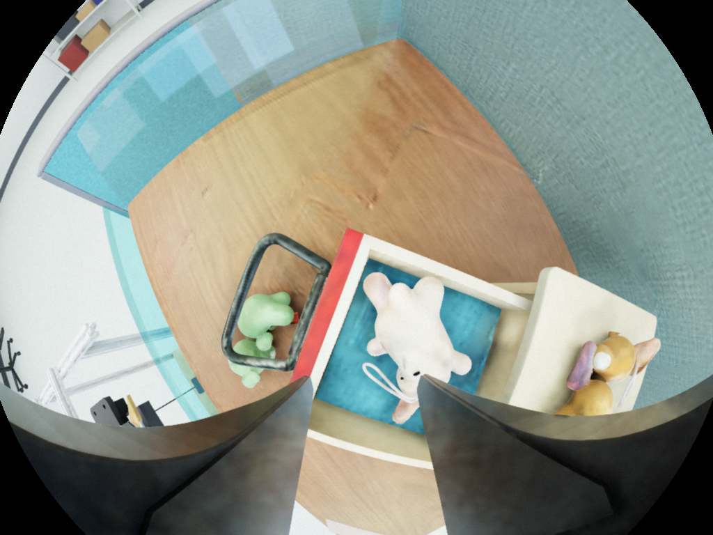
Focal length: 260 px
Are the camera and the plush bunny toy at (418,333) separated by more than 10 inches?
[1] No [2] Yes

[1] No

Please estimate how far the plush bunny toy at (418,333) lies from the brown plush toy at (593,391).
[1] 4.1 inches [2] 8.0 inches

[1] 4.1 inches

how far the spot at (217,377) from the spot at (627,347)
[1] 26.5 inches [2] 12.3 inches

[2] 12.3 inches

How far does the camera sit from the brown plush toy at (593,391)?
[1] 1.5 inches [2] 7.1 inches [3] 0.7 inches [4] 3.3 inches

[4] 3.3 inches

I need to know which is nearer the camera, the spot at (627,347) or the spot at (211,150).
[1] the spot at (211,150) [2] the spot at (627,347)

[2] the spot at (627,347)

